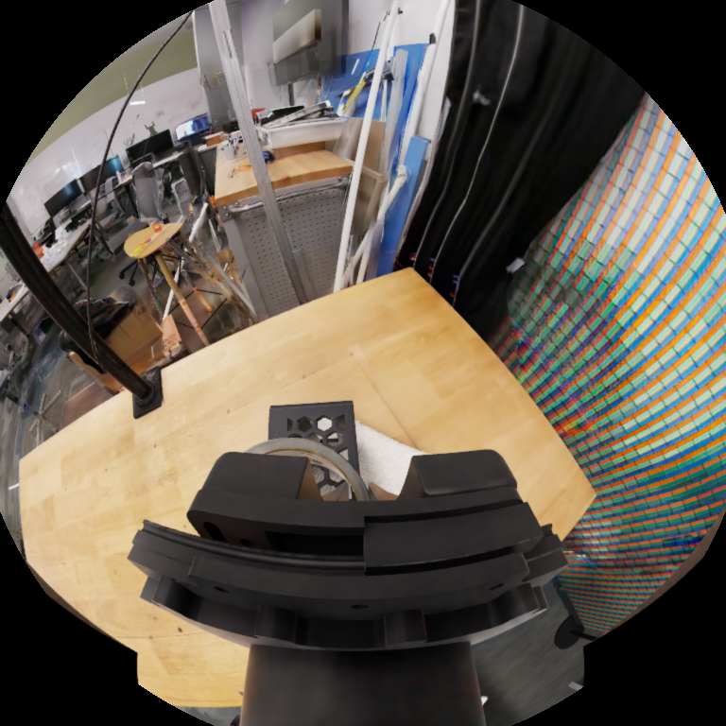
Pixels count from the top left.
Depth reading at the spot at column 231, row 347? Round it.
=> 45 centimetres
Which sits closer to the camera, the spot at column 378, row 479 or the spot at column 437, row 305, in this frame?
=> The spot at column 378, row 479
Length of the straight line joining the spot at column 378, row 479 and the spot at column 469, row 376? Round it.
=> 22 centimetres
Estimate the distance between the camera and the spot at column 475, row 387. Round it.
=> 41 centimetres
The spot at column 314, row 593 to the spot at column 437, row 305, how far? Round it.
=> 53 centimetres
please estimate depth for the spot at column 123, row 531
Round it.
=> 25 centimetres
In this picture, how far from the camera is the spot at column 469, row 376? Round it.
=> 42 centimetres
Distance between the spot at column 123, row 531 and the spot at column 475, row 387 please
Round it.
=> 64 centimetres
